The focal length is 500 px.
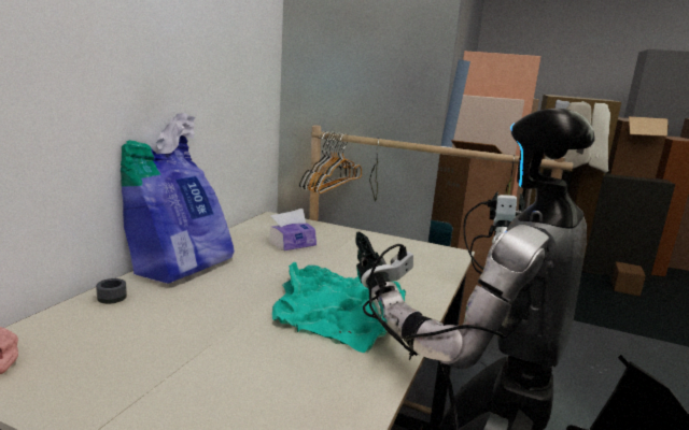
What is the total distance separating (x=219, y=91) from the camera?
153.2 cm

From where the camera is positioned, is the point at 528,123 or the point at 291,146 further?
the point at 291,146

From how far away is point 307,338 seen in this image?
1052mm

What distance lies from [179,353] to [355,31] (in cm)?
141.9

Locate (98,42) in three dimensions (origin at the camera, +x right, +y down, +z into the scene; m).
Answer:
(-0.549, -0.385, 1.108)

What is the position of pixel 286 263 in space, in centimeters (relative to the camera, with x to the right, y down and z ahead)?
(-16.6, 14.1, 143.1)

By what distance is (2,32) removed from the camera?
36.10 inches

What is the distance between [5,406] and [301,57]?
1.451m

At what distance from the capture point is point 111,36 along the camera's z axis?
113.6 cm

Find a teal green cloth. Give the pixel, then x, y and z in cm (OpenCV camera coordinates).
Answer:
(331, 316), at (-3.0, 22.7, 110.7)

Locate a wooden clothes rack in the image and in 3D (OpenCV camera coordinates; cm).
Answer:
(508, 159), at (51.7, -17.4, 156.3)

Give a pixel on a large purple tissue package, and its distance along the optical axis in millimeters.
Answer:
(180, 226), 1255 millimeters

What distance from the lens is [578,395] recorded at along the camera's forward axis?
2227mm

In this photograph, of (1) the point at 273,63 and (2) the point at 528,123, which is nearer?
(2) the point at 528,123

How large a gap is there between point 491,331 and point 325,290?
0.512m

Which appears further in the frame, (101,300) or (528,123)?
(101,300)

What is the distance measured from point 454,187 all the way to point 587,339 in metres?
1.178

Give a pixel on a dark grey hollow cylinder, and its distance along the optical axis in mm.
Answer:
[118, 288], 1132 mm

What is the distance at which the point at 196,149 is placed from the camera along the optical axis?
148.2 cm

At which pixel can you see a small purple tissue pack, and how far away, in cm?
(291, 221), 157.4 cm

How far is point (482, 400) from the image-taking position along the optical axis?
1.175m

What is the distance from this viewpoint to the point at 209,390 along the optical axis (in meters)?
0.863
